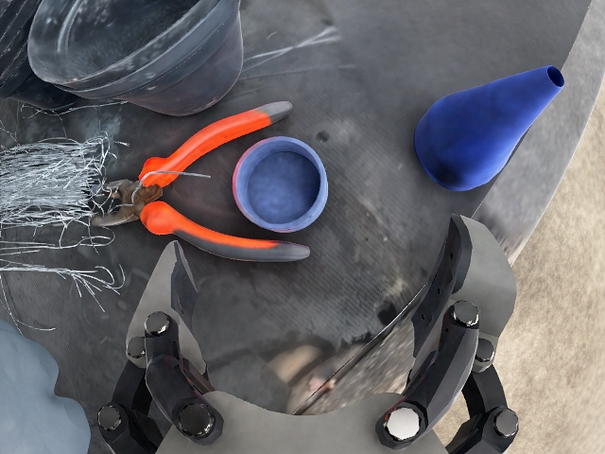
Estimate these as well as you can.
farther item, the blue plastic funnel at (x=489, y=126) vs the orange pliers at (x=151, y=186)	orange pliers
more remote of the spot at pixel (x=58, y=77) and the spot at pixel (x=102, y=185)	spot at pixel (x=102, y=185)
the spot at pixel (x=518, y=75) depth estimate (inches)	4.6
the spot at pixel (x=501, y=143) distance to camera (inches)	5.9
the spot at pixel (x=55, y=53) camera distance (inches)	5.4
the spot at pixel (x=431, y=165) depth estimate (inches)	8.3
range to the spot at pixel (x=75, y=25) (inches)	5.7
